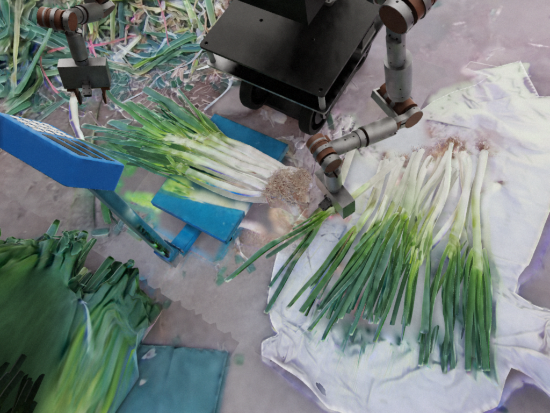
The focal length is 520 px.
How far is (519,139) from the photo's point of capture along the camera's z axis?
1.79 m

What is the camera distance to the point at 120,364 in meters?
1.57

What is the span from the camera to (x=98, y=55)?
7.334 feet

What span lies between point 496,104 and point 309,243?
33.28 inches

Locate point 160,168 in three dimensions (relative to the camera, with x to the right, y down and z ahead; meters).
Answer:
(-0.395, -0.132, 1.807)

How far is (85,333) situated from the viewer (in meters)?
1.56

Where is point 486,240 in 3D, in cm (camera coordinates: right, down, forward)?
(67.5, 10.7, 167.7)

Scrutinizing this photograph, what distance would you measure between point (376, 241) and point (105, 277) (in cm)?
88.3

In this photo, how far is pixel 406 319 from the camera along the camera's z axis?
1.55 metres

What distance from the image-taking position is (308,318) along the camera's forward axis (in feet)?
5.53

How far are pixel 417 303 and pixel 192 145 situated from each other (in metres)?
0.89

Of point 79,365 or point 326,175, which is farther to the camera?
point 79,365

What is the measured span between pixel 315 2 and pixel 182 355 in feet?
3.75

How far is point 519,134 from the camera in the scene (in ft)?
5.89

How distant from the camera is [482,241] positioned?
167.9cm

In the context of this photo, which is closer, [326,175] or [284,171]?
[326,175]

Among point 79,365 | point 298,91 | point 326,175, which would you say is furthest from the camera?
point 298,91

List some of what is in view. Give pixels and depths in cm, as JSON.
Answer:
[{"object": "blue platform scale", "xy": [85, 169], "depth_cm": 105.6}, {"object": "green onion", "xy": [330, 211], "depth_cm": 166.1}]
